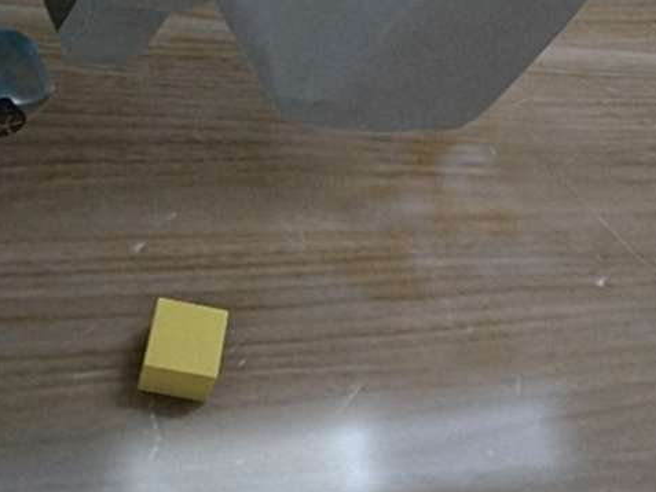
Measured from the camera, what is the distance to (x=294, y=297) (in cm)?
35.8

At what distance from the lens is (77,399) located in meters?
0.320

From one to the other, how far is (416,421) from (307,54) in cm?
24.6

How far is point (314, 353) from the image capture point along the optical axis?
0.349 m

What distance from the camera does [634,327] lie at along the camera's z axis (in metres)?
0.391

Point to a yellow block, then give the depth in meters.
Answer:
(186, 334), 0.313 meters

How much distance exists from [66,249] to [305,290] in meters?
0.092

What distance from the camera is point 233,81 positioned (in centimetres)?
39.8

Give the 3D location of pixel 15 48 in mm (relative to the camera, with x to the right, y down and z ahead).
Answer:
(-84, -53, 241)

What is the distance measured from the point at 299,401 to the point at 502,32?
237 millimetres

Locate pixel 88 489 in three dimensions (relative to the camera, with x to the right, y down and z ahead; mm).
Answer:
(-78, 78, 308)

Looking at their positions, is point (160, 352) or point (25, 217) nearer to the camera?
point (160, 352)

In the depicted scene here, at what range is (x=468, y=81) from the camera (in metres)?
0.128

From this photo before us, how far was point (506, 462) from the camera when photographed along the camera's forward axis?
0.349 meters

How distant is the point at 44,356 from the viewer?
0.323m

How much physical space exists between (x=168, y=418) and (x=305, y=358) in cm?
5.5

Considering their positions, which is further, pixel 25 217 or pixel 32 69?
pixel 25 217

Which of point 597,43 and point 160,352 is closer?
point 160,352
